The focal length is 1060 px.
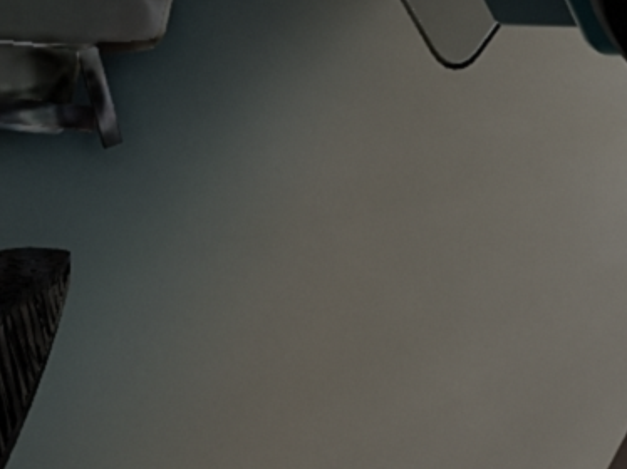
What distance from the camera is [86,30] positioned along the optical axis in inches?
11.74

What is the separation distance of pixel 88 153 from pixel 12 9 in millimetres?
48

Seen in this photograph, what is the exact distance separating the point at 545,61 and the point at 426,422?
164 mm

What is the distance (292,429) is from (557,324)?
162mm

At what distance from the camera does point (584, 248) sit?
19.42 inches

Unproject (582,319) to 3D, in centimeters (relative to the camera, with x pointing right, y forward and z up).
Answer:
(13.0, 50.1, -4.1)

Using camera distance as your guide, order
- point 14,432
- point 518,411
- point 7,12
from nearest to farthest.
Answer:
1. point 14,432
2. point 7,12
3. point 518,411

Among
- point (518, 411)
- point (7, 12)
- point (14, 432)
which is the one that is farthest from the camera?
point (518, 411)

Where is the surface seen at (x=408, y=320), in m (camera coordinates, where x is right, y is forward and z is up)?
(0.038, 0.417, -0.034)

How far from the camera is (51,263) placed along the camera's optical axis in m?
0.19

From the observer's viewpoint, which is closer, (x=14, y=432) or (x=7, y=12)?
(x=14, y=432)

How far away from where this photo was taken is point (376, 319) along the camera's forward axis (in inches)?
15.94

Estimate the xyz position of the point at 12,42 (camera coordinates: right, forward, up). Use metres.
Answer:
(-0.078, 0.285, 0.050)

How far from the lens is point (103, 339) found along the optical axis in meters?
0.33

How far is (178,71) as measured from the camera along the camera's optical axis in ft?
1.09

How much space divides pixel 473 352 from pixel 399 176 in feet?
0.30

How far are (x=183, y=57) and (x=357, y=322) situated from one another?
12.4 cm

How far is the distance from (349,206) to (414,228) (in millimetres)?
37

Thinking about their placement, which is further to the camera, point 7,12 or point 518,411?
point 518,411

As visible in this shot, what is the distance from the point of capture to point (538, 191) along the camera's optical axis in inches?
18.22

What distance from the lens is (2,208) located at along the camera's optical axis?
0.985 ft

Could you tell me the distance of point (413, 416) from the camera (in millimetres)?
427
